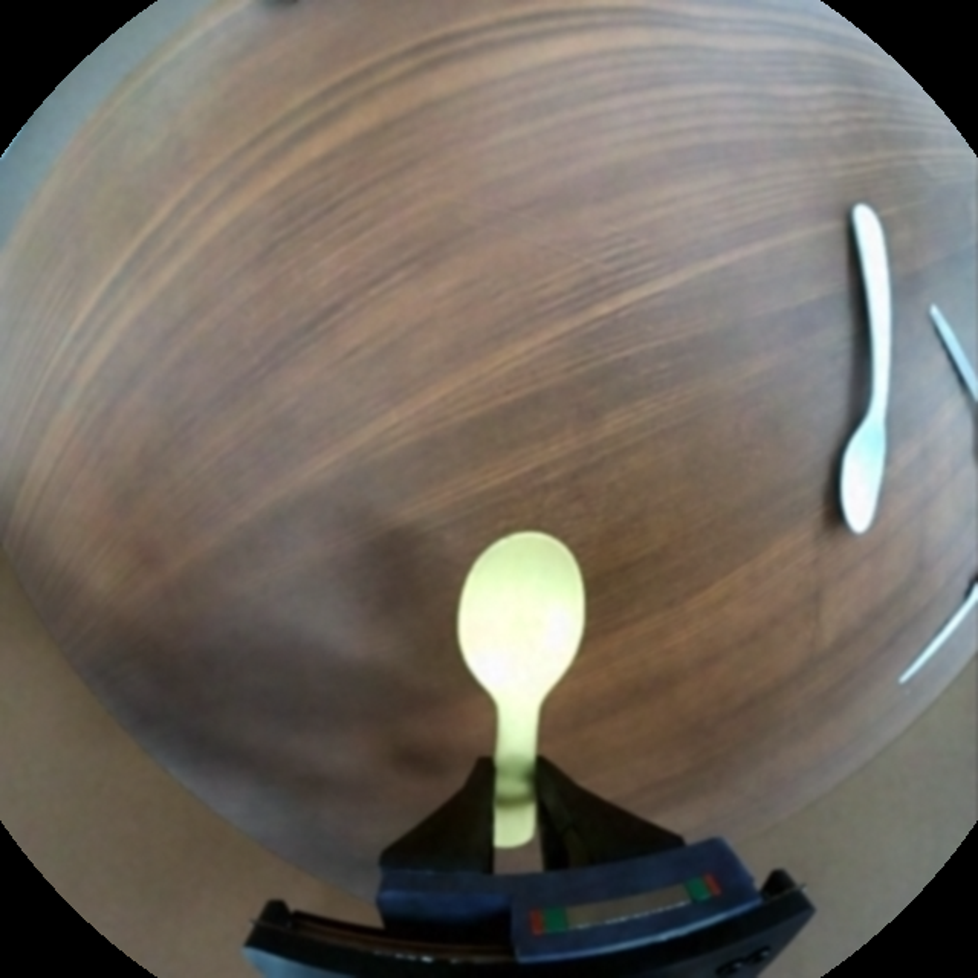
What up/down adjustment of the end effector, in its own frame, centers it on the white spoon at x=871, y=453? [millimetres]
=> up 122 millimetres
Test item: indicate whether the white spoon at x=871, y=453 is located left or right of the gripper.
=> right
By how much should the gripper move forward to bring its tips level with the white spoon at x=871, y=453? [millimetres]
=> 9 millimetres
